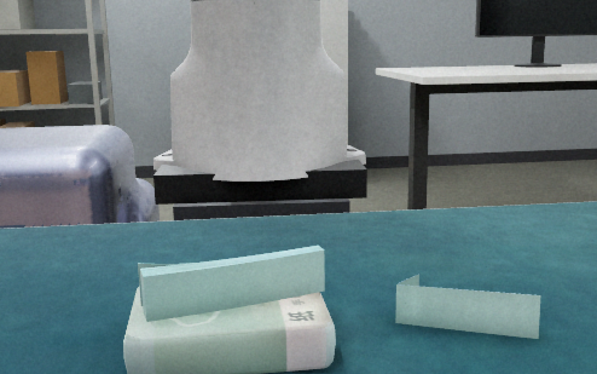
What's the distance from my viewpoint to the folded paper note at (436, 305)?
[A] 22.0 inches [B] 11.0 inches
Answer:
B
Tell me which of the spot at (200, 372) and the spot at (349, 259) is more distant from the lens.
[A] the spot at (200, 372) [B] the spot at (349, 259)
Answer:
B
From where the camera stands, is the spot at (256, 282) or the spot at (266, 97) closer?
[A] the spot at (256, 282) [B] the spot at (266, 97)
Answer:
A
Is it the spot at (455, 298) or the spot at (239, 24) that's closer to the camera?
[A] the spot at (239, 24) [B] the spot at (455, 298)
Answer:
B
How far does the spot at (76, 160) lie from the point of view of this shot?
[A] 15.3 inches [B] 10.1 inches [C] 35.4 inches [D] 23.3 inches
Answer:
D
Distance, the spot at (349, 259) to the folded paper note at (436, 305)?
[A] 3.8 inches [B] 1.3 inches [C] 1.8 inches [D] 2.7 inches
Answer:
A
